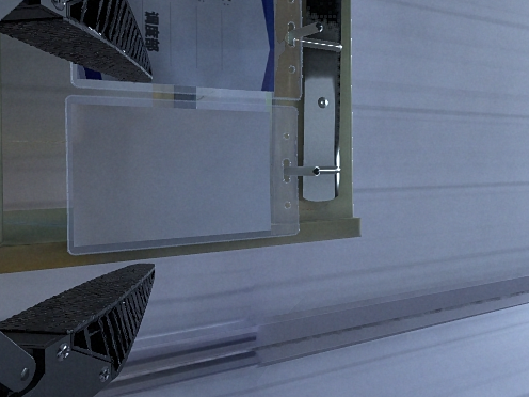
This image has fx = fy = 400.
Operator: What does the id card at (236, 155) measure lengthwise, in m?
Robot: approximately 0.108 m
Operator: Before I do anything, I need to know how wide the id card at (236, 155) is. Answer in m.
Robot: approximately 0.075 m
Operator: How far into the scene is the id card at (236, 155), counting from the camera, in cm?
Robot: approximately 21.7 cm
